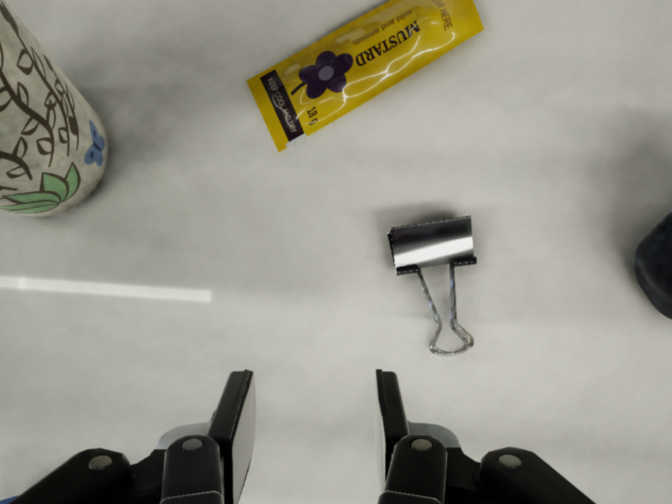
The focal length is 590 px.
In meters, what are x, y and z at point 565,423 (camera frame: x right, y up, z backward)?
(0.092, -0.069, -0.235)

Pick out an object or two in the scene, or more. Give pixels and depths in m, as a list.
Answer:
- black binder clip (425,246): 0.237 m
- yellow packet (410,25): 0.252 m

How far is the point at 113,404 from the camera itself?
0.801ft

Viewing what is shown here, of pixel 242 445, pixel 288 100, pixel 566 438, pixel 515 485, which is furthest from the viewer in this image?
pixel 288 100

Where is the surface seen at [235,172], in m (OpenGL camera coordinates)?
(-0.044, 0.035, -0.256)

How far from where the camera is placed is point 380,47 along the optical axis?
0.253 meters

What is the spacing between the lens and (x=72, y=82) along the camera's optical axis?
0.266 metres

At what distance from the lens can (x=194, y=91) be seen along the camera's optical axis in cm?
26.3

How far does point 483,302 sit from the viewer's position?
243mm

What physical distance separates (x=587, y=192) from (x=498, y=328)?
2.75 inches

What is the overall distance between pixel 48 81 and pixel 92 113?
4.8cm

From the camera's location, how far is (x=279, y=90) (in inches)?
10.11

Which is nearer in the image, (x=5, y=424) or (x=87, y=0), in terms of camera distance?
(x=5, y=424)

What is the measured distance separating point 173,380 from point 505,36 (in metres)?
0.207

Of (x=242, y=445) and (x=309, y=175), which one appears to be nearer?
(x=242, y=445)

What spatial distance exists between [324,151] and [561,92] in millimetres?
106

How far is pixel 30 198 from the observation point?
0.223 metres

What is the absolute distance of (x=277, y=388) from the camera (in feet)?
0.794
